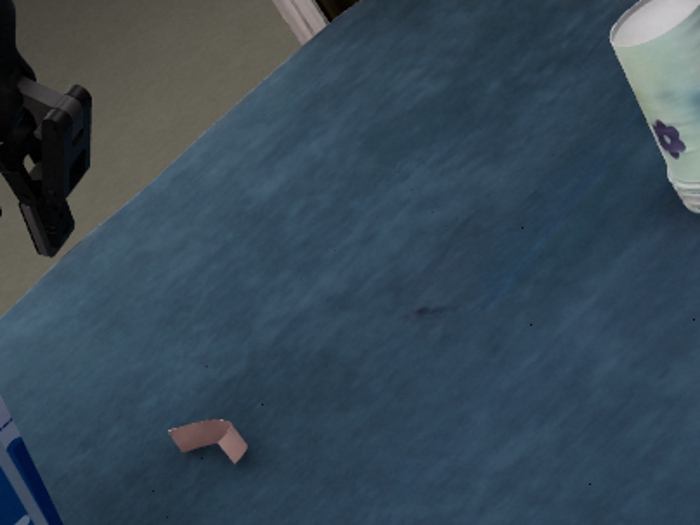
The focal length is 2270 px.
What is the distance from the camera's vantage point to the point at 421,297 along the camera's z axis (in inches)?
48.34

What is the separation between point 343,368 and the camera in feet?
3.98

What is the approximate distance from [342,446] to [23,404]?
34.0 cm

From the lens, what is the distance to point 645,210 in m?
1.17

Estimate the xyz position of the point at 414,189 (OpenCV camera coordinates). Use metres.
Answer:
(0.038, -0.043, 1.345)

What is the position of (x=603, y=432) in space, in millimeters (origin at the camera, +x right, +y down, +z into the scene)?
(114, 76, 1021)

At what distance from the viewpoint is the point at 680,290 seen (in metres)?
1.08

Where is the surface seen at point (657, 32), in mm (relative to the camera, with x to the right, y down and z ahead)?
(146, -110, 1091)

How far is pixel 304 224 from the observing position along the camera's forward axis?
4.582 ft

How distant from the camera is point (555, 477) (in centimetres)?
101.3

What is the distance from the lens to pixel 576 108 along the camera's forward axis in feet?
4.30

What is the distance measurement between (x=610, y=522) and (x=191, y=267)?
1.758 feet

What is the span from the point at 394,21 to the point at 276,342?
1.249ft

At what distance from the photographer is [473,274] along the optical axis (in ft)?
3.99

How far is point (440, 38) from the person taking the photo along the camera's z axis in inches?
59.65
